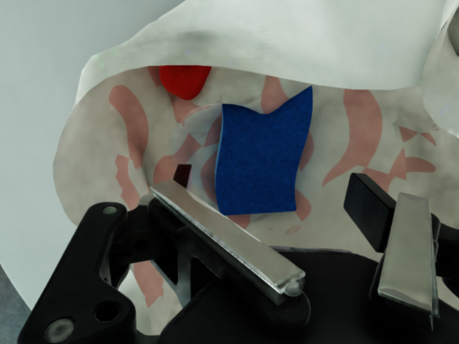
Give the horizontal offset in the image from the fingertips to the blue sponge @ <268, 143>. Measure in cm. 1.1 cm right
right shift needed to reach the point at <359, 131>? Yep
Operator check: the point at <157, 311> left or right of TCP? Left
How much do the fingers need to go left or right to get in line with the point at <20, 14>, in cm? 16.8 cm left
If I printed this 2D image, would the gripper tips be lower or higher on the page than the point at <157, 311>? Higher
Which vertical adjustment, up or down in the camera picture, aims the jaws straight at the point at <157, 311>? Down
